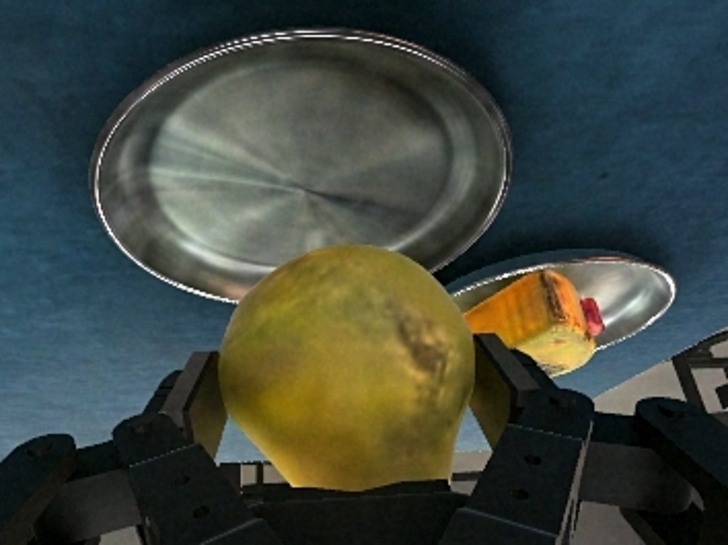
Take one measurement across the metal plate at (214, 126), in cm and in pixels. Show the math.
Physical size ~ 12.8 cm
Opposite edges: (90, 192), (507, 126)
Apparent size = sqrt((507 - 90)**2 + (192 - 126)**2) = 422 px
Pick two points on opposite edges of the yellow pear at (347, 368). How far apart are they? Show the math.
Physical size ~ 6.8 cm
Opposite edges: (217, 368), (475, 368)
Apparent size = 475 - 217 = 258 px
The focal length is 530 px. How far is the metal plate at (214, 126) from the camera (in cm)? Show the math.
Depth = focal length * physical size / apparent size = 530 * 12.8 / 422 = 16.1 cm
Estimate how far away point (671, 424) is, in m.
0.096
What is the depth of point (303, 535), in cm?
7.8
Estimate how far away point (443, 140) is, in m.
0.172
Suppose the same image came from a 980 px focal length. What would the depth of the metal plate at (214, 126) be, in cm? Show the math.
Depth = focal length * physical size / apparent size = 980 * 12.8 / 422 = 29.7 cm
